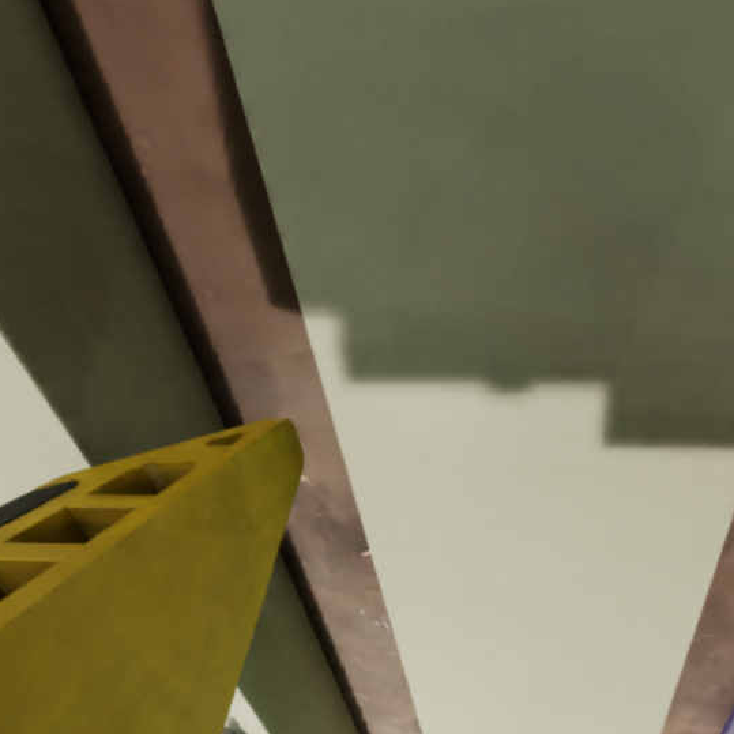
### Need depth of the spot at pixel (105, 411) from the camera.
approximately 4.7 inches

### Need depth of the spot at pixel (556, 46) from the camera.
approximately 1.6 inches

### Need depth of the spot at pixel (353, 248) from the camera.
approximately 2.5 inches

### Need depth of the spot at pixel (443, 688) from the camera.
approximately 5.7 inches

